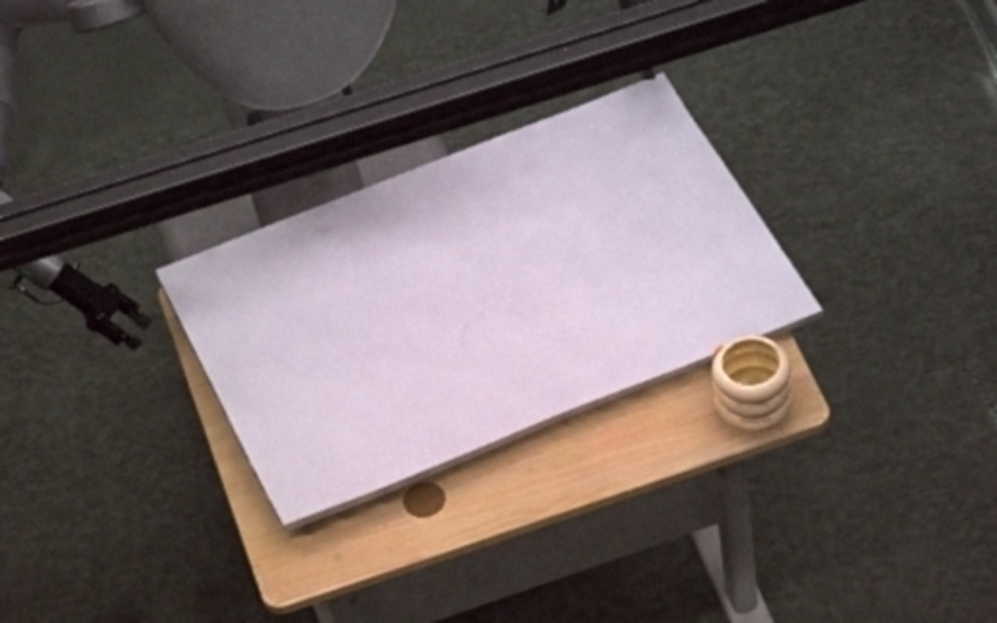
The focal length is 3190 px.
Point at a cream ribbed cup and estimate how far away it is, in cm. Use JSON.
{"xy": [740, 363], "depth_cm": 429.0}
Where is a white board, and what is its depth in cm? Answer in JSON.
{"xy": [394, 324], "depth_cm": 439.6}
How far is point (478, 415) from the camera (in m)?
4.29
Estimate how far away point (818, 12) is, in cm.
277.2
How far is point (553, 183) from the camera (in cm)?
453.5
